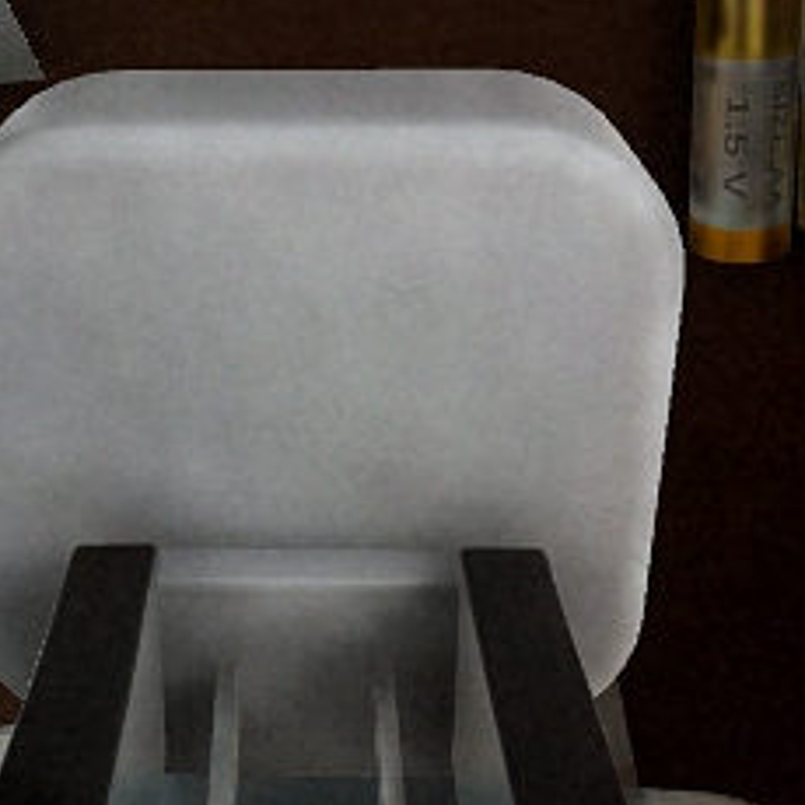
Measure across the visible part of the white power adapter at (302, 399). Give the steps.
True size ≈ 6.0 cm
Endpoints: (302, 70), (302, 776)
Size in the image = 776 − 70 = 706 px
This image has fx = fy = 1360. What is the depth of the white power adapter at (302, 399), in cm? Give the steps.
Depth = focal length × true size ÷ size in the image = 1360 × 6.0 ÷ 706 = 11.6 cm
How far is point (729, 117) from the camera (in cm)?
18.7
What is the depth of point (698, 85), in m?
0.19
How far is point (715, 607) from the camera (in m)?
0.23
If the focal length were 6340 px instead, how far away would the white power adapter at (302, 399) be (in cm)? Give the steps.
Depth = focal length × true size ÷ size in the image = 6340 × 6.0 ÷ 706 = 53.9 cm
